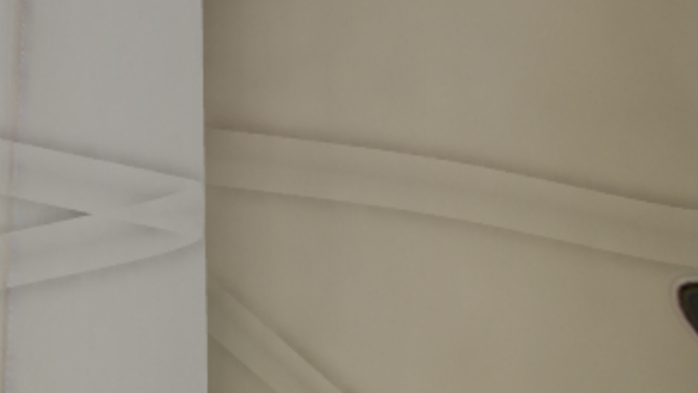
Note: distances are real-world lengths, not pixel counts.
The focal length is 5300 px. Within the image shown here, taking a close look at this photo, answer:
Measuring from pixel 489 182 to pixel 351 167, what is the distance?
0.06 metres

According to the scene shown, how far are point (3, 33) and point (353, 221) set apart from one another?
6.43 inches

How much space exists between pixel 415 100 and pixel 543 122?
0.06 meters

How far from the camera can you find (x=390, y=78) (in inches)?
84.34

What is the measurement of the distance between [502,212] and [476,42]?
0.07 meters

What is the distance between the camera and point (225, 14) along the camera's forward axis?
7.068 feet

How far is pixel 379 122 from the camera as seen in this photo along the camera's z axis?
2151 mm

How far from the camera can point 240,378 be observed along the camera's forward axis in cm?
221.6

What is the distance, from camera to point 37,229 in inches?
85.54

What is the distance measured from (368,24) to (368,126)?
0.04m

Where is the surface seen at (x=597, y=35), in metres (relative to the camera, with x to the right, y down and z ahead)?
(0.098, -0.064, 2.093)

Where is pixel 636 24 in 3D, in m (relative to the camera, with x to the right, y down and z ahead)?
(0.113, -0.067, 2.082)

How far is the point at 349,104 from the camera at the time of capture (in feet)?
7.06

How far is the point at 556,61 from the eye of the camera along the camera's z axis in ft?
6.91

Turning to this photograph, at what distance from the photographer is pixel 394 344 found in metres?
2.19

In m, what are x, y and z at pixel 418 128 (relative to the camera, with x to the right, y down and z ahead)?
(0.028, -0.028, 2.146)

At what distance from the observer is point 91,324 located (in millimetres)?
2182

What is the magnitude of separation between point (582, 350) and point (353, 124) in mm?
131
